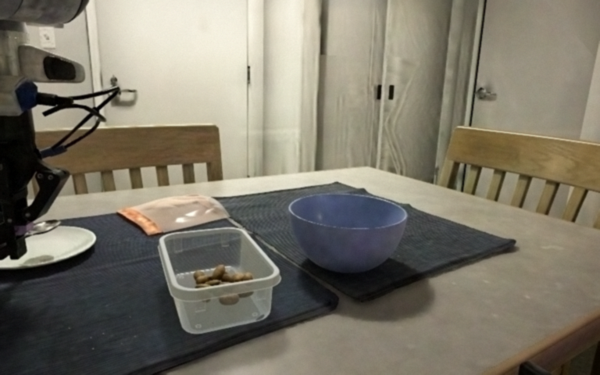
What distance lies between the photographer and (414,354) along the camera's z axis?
0.355 meters

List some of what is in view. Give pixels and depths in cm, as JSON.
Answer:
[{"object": "chair", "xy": [555, 165], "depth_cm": 88.3}, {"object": "clear container", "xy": [213, 304], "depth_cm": 36.1}, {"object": "grey spoon", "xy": [42, 229], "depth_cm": 50.5}, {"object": "blue bowl", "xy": [356, 234], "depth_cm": 44.4}]

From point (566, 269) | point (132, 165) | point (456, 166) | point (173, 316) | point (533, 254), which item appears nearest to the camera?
point (173, 316)

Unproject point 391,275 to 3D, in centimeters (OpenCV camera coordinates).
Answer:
(11.4, 10.9, 49.7)

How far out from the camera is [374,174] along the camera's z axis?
1094 millimetres

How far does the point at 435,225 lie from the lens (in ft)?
2.260

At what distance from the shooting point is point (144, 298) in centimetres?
42.6

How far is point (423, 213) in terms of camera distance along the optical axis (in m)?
0.750

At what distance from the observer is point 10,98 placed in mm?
310

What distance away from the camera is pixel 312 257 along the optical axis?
485 mm

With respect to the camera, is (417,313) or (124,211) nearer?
(417,313)

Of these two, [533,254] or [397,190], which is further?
[397,190]

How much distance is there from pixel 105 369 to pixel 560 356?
41.5 cm

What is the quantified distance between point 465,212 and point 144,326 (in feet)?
2.026

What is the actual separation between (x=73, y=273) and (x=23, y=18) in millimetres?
286

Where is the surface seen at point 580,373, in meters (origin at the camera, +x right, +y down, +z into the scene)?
(1.019, 0.675, 1.458)

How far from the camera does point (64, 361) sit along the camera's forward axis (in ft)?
1.077

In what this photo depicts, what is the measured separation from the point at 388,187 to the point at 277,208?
0.328 metres
